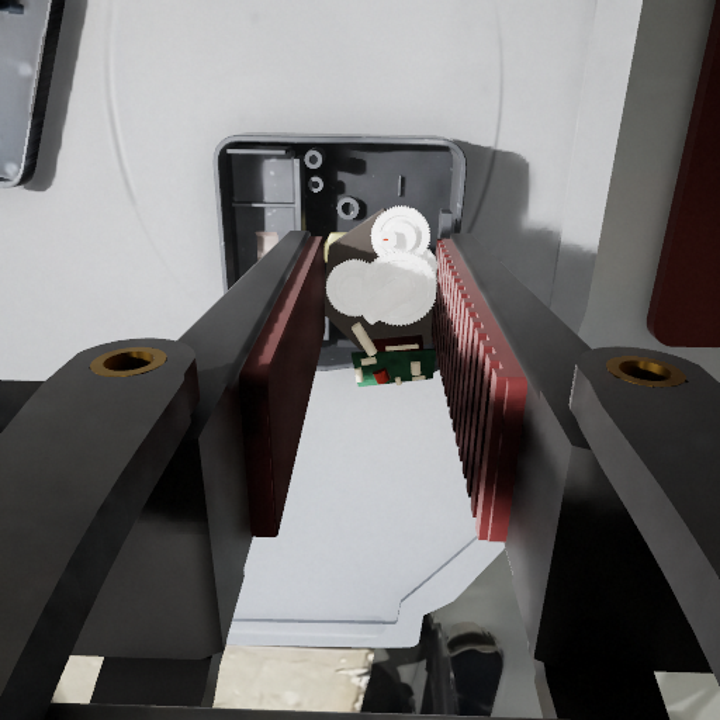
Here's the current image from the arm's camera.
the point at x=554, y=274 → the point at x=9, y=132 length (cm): 14.2
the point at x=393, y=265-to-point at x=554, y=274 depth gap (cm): 3.7
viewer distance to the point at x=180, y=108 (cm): 14.1
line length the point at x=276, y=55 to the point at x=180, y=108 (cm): 2.6
